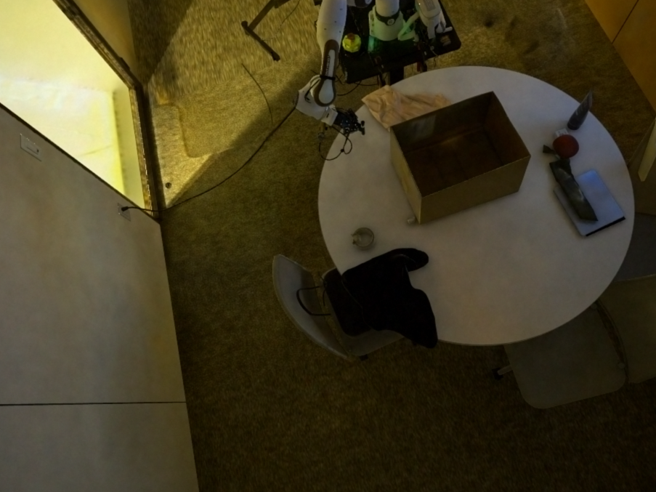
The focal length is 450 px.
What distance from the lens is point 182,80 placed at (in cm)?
343.6

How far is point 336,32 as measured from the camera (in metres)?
1.79

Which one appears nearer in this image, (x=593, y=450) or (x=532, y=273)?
(x=532, y=273)

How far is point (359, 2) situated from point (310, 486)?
234.4cm

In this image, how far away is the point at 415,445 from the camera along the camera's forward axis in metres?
2.40

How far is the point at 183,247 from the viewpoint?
9.782ft

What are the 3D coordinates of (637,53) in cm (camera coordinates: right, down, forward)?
(191.9, -119.4, 279.6)

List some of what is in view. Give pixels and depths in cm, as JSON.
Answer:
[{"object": "laptop", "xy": [585, 181], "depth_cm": 196.6}, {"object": "black clothing", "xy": [407, 316], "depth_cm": 178.5}, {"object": "chair", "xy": [313, 329], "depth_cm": 190.0}, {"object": "cardboard box", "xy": [426, 174], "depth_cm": 209.2}, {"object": "headset", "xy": [429, 12], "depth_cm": 211.3}]

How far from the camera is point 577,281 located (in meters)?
1.85

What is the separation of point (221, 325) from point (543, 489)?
1952mm

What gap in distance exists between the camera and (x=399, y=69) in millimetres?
2429

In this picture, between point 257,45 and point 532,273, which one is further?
point 257,45

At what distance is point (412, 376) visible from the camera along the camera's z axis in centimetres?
251.5

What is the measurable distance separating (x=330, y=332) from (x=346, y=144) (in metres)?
0.92

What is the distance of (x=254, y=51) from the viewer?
3422 millimetres

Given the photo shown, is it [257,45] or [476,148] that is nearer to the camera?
[476,148]

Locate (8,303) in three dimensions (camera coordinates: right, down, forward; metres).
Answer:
(-1.112, 0.199, 1.569)

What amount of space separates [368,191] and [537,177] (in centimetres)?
75.8
